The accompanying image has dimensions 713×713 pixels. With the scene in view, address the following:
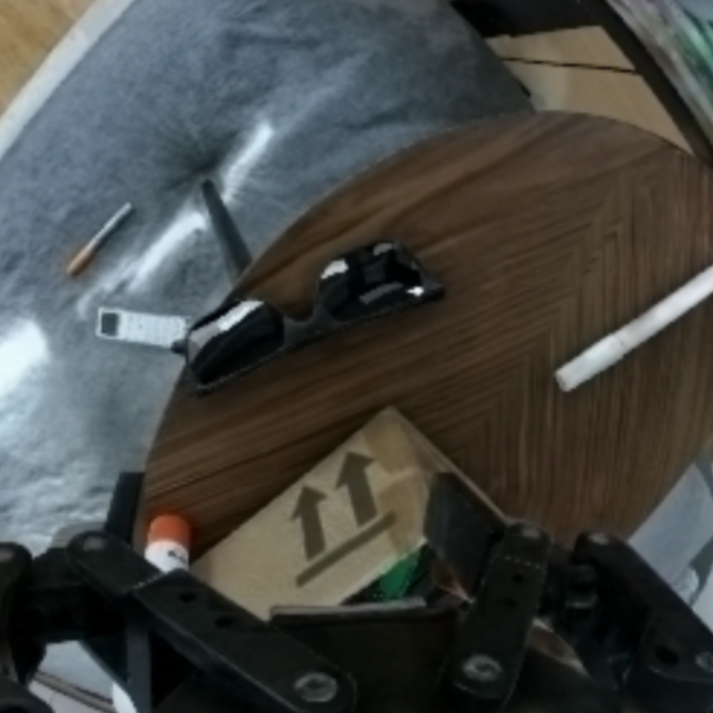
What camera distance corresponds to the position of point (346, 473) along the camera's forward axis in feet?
0.969

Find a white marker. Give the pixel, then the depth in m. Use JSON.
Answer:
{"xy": [644, 328], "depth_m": 0.320}

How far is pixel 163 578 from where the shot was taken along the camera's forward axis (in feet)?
0.272

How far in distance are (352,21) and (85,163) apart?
1.338 feet

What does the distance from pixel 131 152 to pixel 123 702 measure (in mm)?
659

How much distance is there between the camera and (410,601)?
9.7cm

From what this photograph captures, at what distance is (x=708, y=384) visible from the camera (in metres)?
0.373

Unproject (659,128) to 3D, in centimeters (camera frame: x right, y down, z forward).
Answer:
(85.9, -60.8, 127.7)

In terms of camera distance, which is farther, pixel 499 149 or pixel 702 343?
pixel 702 343

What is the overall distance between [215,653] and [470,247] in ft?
0.839

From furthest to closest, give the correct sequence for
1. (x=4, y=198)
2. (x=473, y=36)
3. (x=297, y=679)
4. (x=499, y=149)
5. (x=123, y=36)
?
(x=473, y=36) > (x=4, y=198) > (x=123, y=36) > (x=499, y=149) > (x=297, y=679)

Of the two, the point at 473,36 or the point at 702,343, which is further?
the point at 473,36

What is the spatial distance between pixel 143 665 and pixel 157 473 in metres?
0.241

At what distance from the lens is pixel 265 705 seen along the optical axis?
63 mm

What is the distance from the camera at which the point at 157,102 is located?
0.635 metres

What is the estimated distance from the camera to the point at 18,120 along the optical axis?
2.060 feet

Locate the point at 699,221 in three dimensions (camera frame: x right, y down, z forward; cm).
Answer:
(23.4, -9.0, 31.5)

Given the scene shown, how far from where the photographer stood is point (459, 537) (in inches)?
5.67

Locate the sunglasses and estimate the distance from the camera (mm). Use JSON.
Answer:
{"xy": [372, 282], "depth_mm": 266}
